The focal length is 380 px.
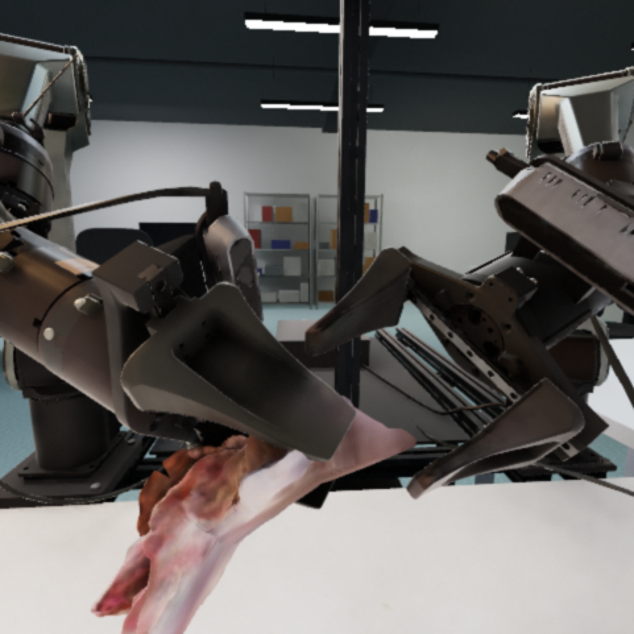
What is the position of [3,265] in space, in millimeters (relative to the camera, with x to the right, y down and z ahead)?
(-146, -24, 178)

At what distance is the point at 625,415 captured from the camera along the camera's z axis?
617mm

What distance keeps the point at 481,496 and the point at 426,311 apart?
0.301 meters

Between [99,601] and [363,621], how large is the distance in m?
0.226

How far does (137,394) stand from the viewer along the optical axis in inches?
5.02

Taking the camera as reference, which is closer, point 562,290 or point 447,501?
point 562,290

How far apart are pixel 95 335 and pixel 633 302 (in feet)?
0.724

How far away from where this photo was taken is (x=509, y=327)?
0.635 ft

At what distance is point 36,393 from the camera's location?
40.7 centimetres

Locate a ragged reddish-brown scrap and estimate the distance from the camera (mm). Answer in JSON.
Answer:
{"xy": [195, 527], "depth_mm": 128}

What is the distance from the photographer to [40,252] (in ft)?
0.628

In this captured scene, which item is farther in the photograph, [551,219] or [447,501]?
[447,501]

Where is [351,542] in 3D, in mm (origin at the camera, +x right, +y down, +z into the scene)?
(32, 209, 353)

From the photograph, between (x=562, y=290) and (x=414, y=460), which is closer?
(x=562, y=290)

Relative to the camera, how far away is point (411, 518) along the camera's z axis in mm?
383

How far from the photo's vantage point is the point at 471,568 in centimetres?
32.4

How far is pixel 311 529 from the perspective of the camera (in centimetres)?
36.9

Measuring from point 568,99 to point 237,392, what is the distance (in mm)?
431
